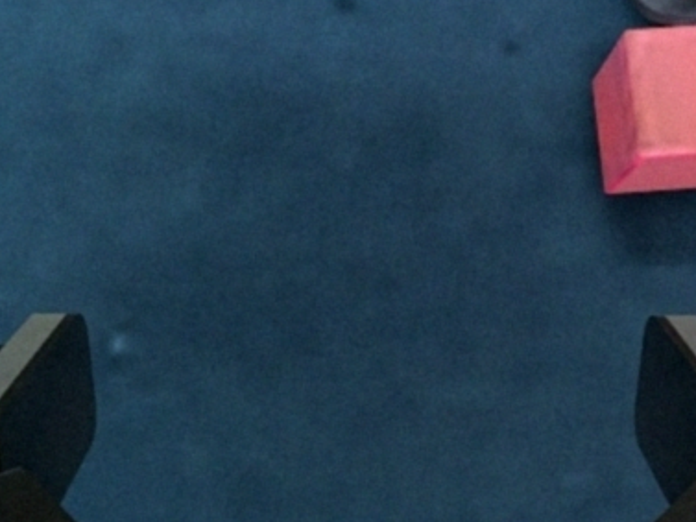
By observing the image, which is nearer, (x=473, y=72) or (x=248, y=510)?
(x=248, y=510)

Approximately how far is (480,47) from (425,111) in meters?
0.027

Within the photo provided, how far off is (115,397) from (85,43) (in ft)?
0.357

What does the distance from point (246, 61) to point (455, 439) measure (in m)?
0.130

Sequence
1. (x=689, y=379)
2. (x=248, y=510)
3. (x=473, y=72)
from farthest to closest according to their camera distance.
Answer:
(x=473, y=72) → (x=248, y=510) → (x=689, y=379)

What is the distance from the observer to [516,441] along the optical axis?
0.270 m

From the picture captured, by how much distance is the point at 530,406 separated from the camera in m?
0.272

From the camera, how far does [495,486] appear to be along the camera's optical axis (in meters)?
0.268

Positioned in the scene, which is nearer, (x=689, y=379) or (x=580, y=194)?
(x=689, y=379)

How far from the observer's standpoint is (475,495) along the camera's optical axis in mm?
267

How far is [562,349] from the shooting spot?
27.5cm

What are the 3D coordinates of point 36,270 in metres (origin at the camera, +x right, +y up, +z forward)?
(-0.092, -0.003, 0.282)

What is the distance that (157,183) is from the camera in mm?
287

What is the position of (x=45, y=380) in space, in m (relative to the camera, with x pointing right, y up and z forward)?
(-0.040, -0.016, 0.127)

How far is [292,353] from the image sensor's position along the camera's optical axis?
27.6 centimetres

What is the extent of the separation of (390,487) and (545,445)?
1.82 inches

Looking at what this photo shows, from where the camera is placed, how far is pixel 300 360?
0.276 metres
